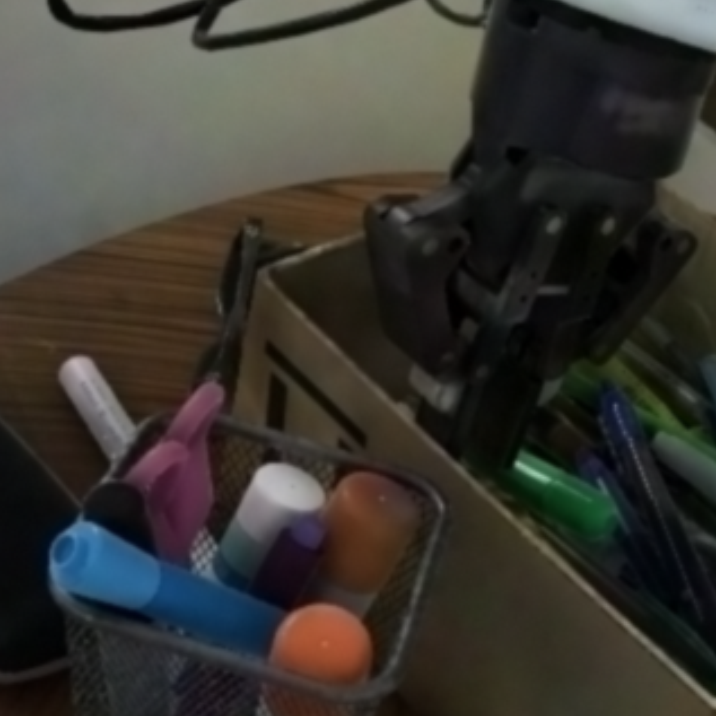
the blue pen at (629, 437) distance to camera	66.8 cm
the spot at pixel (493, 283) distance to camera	60.2 cm
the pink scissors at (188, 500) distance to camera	53.0 cm
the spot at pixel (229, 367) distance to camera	72.8 cm
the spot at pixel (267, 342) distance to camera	62.8 cm
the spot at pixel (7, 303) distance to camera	77.1 cm
